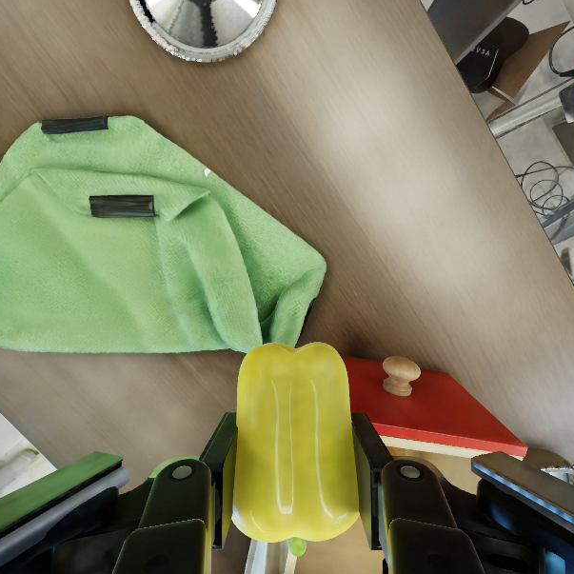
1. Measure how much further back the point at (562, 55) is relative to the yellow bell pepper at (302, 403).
69.3 centimeters
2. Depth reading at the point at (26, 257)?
24.1 centimeters
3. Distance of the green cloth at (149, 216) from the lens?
22.2 centimeters
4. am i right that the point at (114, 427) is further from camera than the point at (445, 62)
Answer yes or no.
Yes
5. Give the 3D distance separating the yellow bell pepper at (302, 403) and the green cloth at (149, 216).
18.2 centimeters
